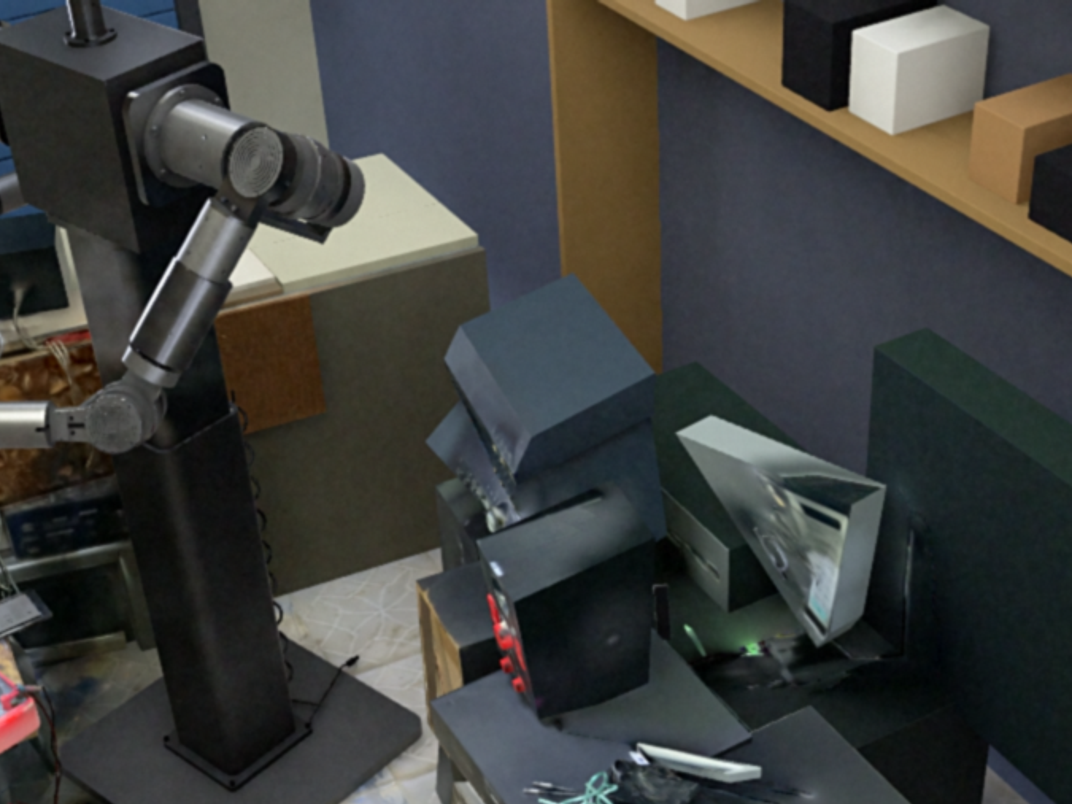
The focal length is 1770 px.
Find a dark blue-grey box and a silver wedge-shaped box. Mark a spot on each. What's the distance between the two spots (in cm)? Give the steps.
Dark blue-grey box: pixel (550, 412), depth: about 242.4 cm
Silver wedge-shaped box: pixel (836, 531), depth: about 247.9 cm
Gap across the image: about 43.4 cm
Depth gap = 247.9 - 242.4 = 5.5 cm
Straight-line distance = sqrt(gap across the image^2 + depth gap^2) = sqrt(43.4^2 + 5.5^2) = 43.7 cm
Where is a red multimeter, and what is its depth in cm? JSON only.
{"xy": [2, 725], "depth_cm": 217.2}
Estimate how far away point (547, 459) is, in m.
2.418
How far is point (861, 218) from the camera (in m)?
2.873
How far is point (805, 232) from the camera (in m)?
3.032
